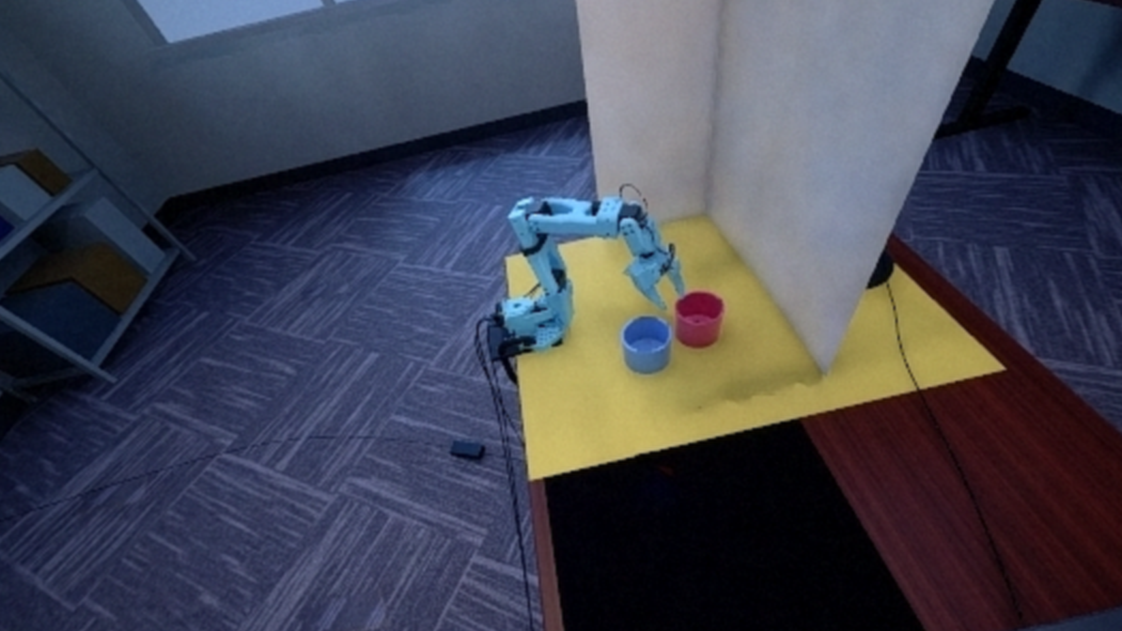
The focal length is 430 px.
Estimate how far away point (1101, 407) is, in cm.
131.8
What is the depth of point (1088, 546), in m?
0.48
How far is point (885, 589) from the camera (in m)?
0.48
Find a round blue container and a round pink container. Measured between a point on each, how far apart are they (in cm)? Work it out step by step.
Round blue container: pixel (648, 343), depth ≈ 75.5 cm
Round pink container: pixel (693, 336), depth ≈ 71.7 cm
Offset across the image ≈ 6.9 cm
Depth offset = 75.5 − 71.7 = 3.8 cm
Total distance = √(offset across the image² + depth offset²) = √(6.9² + 3.8²) = 7.9 cm
